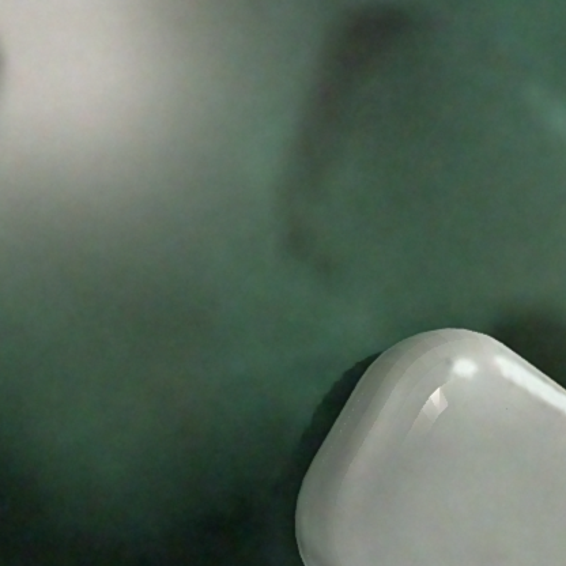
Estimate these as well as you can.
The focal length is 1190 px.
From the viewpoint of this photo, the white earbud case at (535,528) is 18.5 centimetres away.
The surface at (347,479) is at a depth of 17.7 centimetres.
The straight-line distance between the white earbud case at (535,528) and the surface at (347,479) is 3.2 centimetres.
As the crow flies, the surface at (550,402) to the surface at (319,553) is 4.5 centimetres.
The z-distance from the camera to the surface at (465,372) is 18.4 centimetres.
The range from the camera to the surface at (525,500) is 18.5 centimetres.
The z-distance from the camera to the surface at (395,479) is 17.7 centimetres.
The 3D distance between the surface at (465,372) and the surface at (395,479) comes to 2.1 centimetres.
